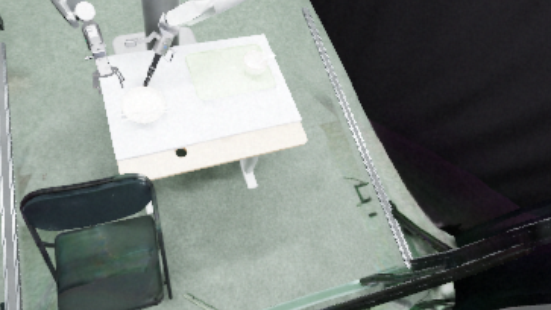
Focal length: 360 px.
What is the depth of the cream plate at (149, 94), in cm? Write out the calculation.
Physical span ≈ 18.1 cm
Edge pixels: (121, 105), (166, 105)
Apparent span = 166 - 121 = 45 px
Depth = focal length × physical span / apparent span = 360 × 18.1 / 45 = 144.8 cm
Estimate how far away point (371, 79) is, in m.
2.253
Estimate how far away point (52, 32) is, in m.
2.329
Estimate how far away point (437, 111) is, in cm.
182.8
